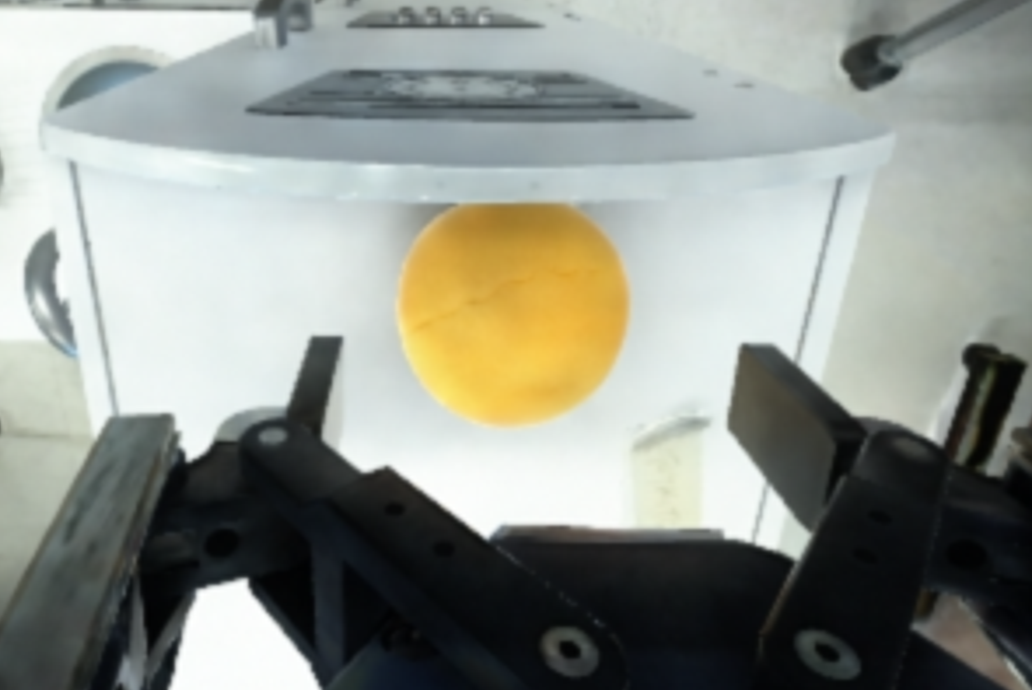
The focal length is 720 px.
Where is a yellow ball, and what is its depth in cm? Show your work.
Position in the image: (502, 302)
Edge pixels: (398, 315), (628, 315)
Size in the image = 628 − 398 = 230 px
Physical size ≈ 6.0 cm
Distance from the camera = focal length × physical size ÷ size in the image = 720 × 6.0 ÷ 230 = 18.8 cm
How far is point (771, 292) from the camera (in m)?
0.236
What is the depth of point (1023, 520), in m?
0.105
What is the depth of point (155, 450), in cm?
10.3
